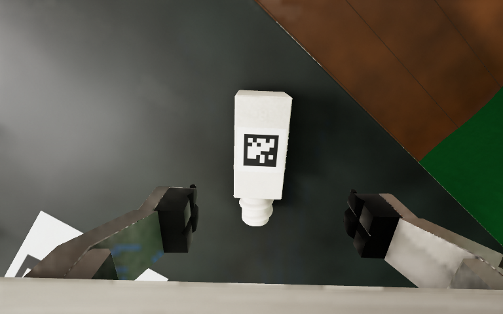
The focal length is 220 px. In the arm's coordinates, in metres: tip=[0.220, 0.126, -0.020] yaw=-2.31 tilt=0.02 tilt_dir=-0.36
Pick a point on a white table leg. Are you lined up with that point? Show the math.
White table leg: pixel (266, 131)
Where the gripper would land: (266, 164)
Offset right in the image: about -0.001 m
Offset up in the image: about 0.019 m
Image right, in the arm's axes = (cos(yaw), sin(yaw)) = (cos(-2.31), sin(-2.31)) = (-0.674, -0.739)
Image up, in the arm's axes = (-sin(yaw), cos(yaw)) = (0.739, -0.674)
Move = offset right * image right + offset up * image up = -0.001 * (-0.674, -0.739) + 0.019 * (0.739, -0.674) = (0.015, -0.012) m
Target = tip + move = (0.220, 0.126) + (0.015, -0.012) = (0.235, 0.114) m
Distance to move = sqrt(0.015^2 + (-0.012)^2) = 0.019 m
Lined up (within 0.02 m)? 0.019 < 0.02, so yes
